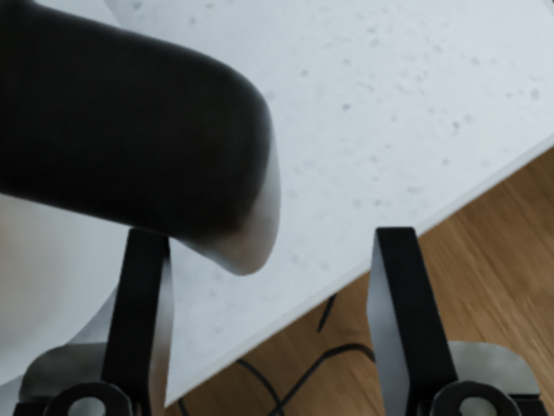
Tell me whether the surface at column 397, row 33 is closer to the camera than the surface at column 409, row 262.
[A] Yes [B] No
B
Depth estimate for the surface at column 0, row 405, please.
[A] 0.260 m [B] 0.057 m [C] 0.157 m [D] 0.095 m
A
Can you estimate how far the surface at column 372, row 71 is from the surface at column 182, row 279?
[A] 0.101 m [B] 0.210 m
A
Estimate the camera's range to the surface at column 182, row 279.
[A] 0.173 m [B] 0.271 m
B
Depth to the surface at column 296, row 174, please.
[A] 0.502 m [B] 0.901 m [C] 0.155 m [D] 0.279 m
D
Need depth of the surface at column 433, row 106 from the camera.
[A] 0.108 m [B] 0.176 m [C] 0.287 m [D] 0.067 m
C
I need to know if the surface at column 372, row 71 is closer than 0.48 m to the camera.
[A] Yes [B] No
A
